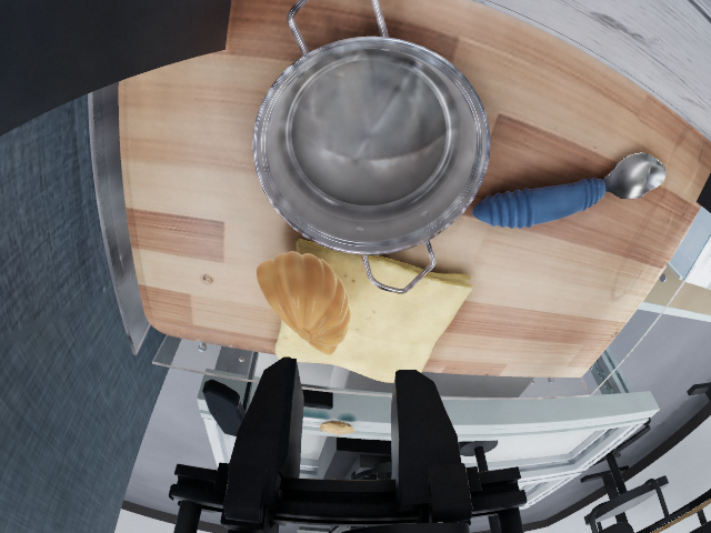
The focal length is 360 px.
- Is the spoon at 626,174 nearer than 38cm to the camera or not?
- Yes
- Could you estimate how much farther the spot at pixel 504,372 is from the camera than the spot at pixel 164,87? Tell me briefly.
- Close to 13.7cm.
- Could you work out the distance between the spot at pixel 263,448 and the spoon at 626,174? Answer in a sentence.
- They're about 23.3cm apart.
